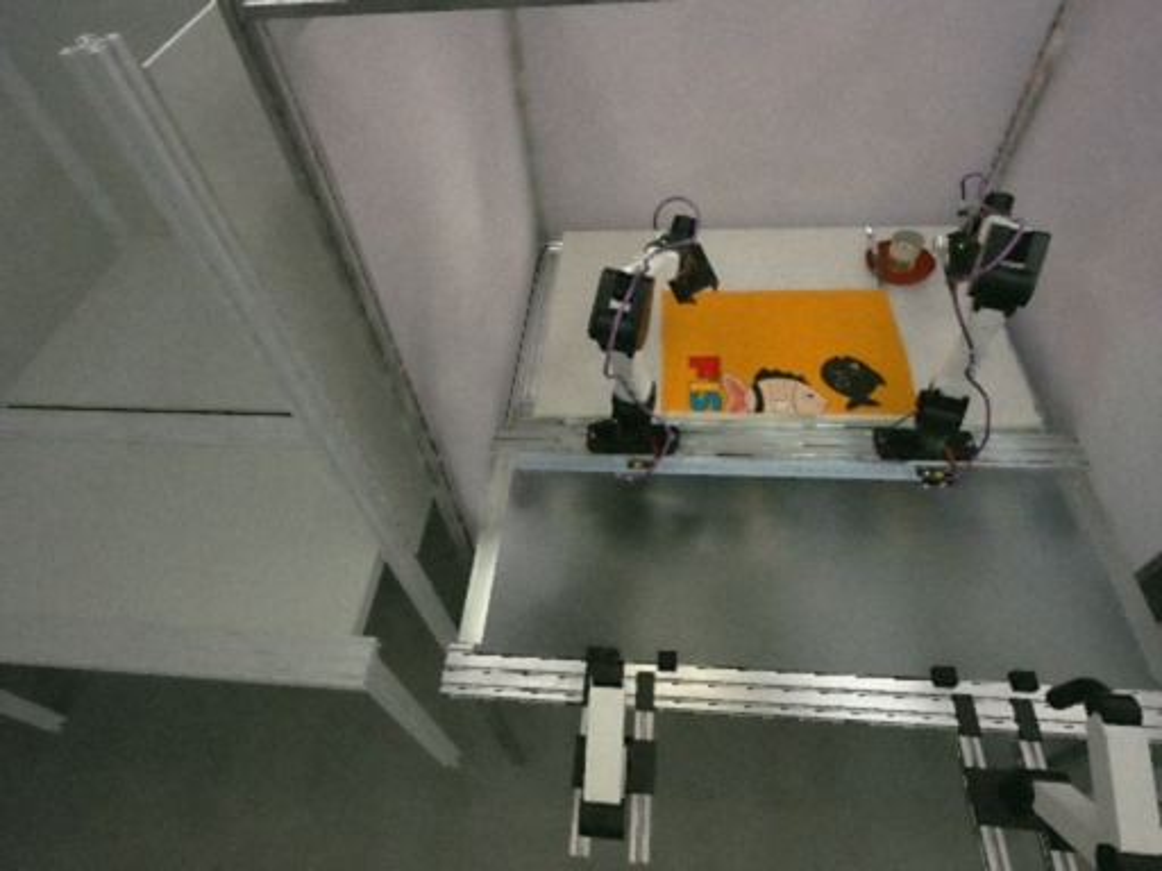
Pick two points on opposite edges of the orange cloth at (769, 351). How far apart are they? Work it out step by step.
True span ~ 57.1 cm
Edges: (662, 351), (905, 351)
Span in pixels = 905 - 662 = 243 px
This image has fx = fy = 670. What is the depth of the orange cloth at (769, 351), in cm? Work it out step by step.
Distance from the camera = focal length * true span / span in pixels = 670 * 57.1 / 243 = 157.4 cm
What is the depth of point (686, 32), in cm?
155.1
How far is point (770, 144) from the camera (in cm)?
173.9
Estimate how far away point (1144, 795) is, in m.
0.762
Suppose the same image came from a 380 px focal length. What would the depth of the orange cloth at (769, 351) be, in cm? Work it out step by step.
Distance from the camera = focal length * true span / span in pixels = 380 * 57.1 / 243 = 89.3 cm
